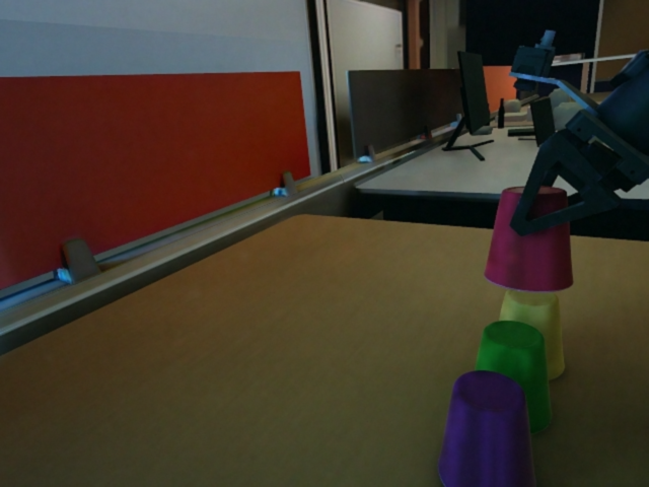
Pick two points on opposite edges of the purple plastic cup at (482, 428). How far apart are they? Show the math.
Physical span ≈ 6.2 cm
Opposite edges: (445, 428), (530, 428)
Span in the image = 530 - 445 = 85 px
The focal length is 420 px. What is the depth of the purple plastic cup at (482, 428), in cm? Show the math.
Depth = focal length · physical span / span in the image = 420 · 6.2 / 85 = 30.6 cm
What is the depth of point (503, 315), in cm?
46.3
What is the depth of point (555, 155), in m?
0.309
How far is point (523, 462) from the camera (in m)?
0.312
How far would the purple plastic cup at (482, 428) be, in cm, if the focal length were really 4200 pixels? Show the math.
Depth = focal length · physical span / span in the image = 4200 · 6.2 / 85 = 306.4 cm
